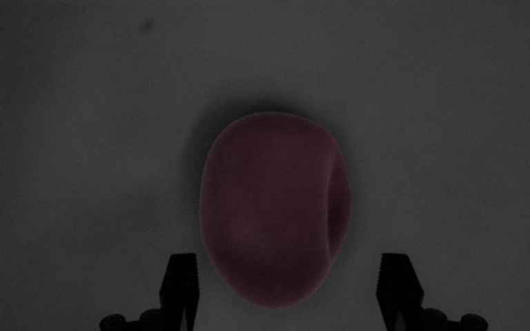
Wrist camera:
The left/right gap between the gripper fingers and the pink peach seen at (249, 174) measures 0.5 inches to the left.
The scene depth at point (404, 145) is 8.3 inches.
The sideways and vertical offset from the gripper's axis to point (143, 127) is 2.3 inches to the left and 0.9 inches up.
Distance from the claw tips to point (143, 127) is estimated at 3.5 inches.
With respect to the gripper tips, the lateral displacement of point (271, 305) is 0.2 inches to the left.
